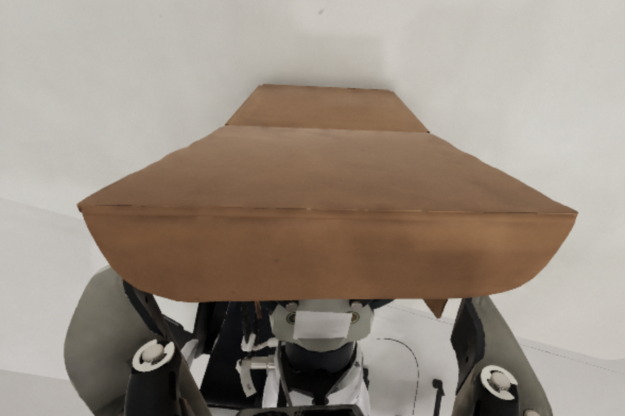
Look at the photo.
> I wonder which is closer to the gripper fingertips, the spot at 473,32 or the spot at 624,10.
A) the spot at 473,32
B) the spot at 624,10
A
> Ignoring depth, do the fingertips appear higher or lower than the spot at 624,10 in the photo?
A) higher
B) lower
B
